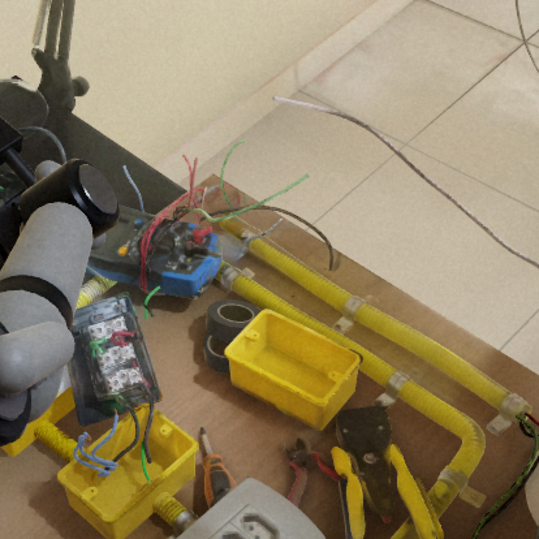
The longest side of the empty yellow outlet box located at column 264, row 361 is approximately 115 mm.
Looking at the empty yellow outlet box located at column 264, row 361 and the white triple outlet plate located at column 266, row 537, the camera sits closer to the white triple outlet plate.
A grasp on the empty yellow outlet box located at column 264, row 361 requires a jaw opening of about 77 mm.
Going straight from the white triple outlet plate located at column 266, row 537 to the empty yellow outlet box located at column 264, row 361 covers 217 mm.
